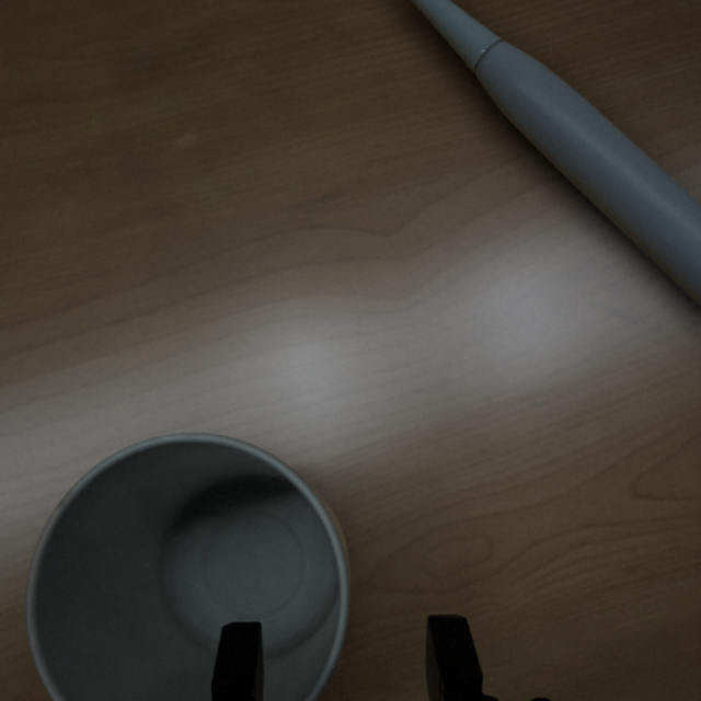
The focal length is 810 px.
From the viewpoint of this photo, the white electric toothbrush near column 544, row 113 is 28.4 centimetres away.
The real-world distance between the surface at column 548, row 168 and the surface at column 191, row 486 is approximately 17.3 centimetres.
From the viewpoint of this photo, the surface at column 126, row 406 is 29.3 centimetres away.
